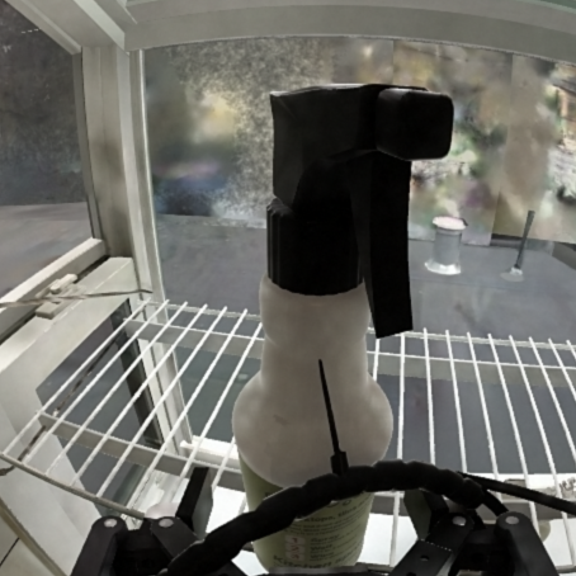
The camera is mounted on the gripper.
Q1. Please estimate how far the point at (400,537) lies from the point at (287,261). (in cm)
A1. ~57.8 cm

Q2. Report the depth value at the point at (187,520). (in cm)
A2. Depth: 13.0 cm.

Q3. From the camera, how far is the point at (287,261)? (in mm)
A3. Maybe 119 mm.

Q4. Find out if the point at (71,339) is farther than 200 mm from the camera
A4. yep

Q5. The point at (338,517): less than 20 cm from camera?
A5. yep

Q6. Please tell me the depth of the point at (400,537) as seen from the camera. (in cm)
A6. Roughly 52.7 cm from the viewpoint.

